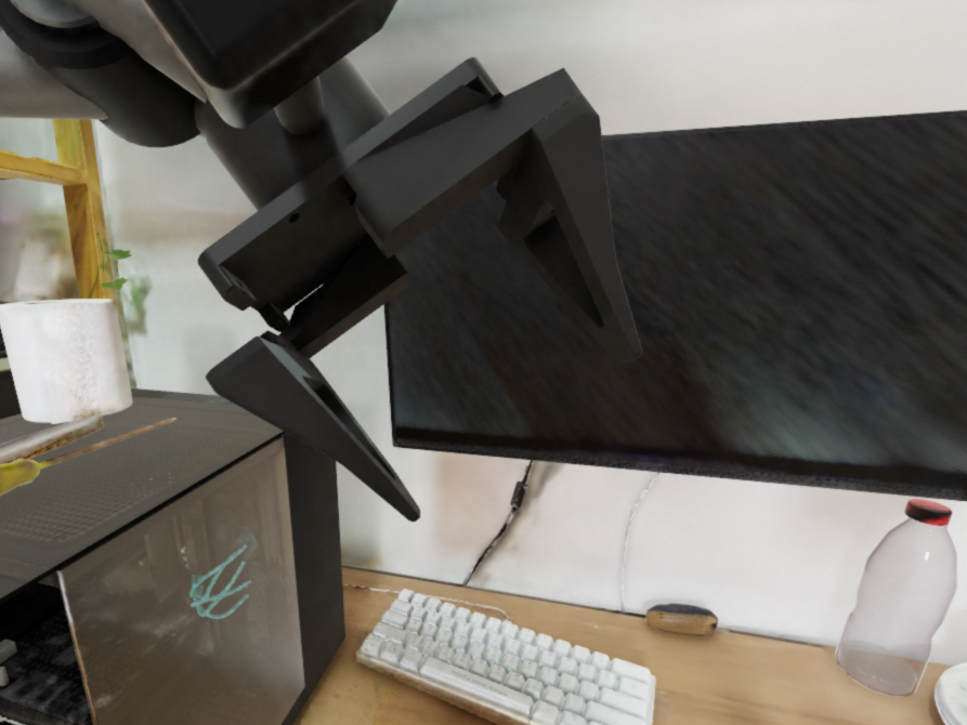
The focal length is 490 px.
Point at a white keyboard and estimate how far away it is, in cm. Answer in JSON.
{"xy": [592, 703], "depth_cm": 45.5}
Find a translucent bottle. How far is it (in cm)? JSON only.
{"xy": [916, 597], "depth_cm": 46.2}
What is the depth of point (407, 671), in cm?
51.2
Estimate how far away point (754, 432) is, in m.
0.418
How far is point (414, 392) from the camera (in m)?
0.488
